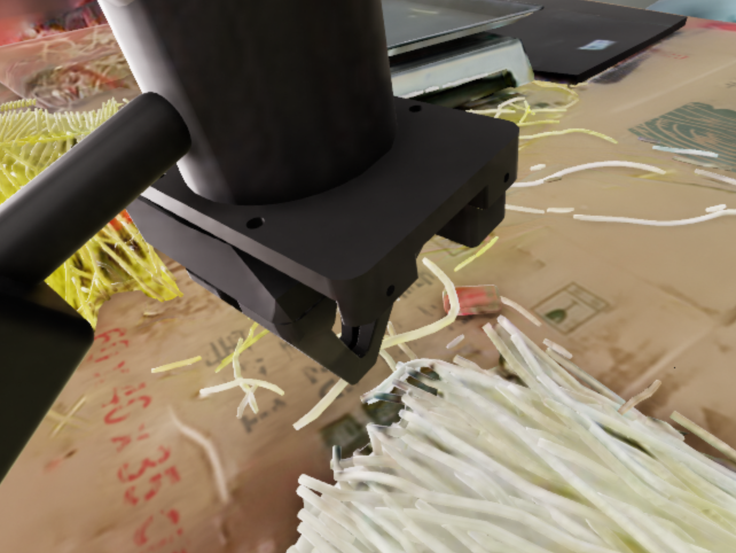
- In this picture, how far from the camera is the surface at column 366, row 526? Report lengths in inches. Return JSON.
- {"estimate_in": 8.3}
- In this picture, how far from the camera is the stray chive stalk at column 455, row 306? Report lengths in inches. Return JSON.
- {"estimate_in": 8.5}
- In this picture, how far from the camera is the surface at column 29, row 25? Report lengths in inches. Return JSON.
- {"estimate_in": 44.7}
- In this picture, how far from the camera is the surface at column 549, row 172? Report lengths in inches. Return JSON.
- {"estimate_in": 18.3}
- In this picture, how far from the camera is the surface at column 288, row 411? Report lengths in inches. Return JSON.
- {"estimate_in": 11.4}
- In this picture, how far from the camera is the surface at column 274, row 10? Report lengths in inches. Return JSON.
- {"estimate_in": 3.4}
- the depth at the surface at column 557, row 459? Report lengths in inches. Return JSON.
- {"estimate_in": 8.2}
